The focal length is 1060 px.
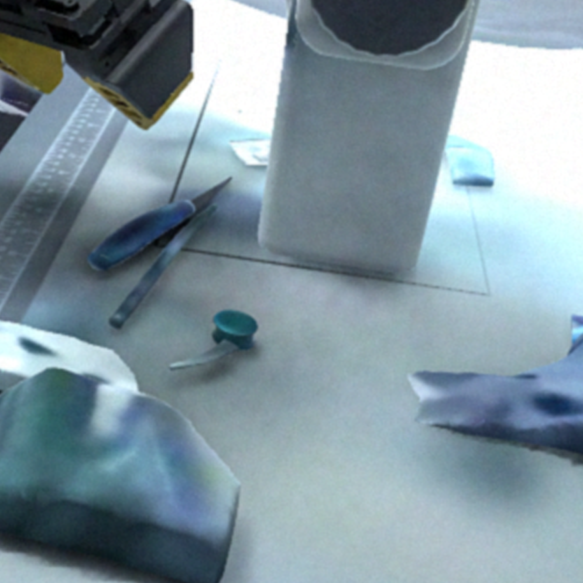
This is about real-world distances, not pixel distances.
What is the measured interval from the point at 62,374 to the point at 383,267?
0.220 meters

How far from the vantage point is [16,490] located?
1.175ft

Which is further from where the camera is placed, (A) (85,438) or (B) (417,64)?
(B) (417,64)

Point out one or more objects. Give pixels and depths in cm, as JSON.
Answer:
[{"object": "teal-green angular block", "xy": [65, 439], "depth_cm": 37.9}, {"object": "white paper tag", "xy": [259, 153], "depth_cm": 68.0}]

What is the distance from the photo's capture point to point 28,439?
380 millimetres

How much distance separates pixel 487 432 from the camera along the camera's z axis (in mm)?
458

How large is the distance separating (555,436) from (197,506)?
6.86 inches

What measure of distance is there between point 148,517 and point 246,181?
0.328m

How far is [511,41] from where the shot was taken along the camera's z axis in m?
0.969

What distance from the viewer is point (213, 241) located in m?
0.576

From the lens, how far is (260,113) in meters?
0.747

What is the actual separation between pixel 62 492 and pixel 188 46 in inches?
9.83

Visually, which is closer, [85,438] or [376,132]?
[85,438]

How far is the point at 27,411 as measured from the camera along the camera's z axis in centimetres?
39.1

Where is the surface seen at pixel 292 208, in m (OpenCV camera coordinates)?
(0.000, -0.043, 0.555)

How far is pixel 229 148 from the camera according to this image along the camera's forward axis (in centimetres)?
68.7

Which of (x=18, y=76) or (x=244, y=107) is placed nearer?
(x=18, y=76)

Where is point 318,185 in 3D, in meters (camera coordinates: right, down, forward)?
(0.014, -0.054, 0.547)
